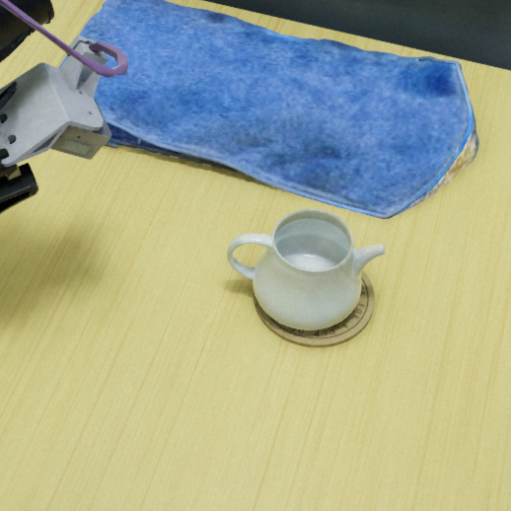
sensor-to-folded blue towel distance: 100.7 cm
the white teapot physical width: 10.1 cm
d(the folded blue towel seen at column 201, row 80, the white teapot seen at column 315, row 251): 20.8 cm
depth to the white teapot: 90.5 cm
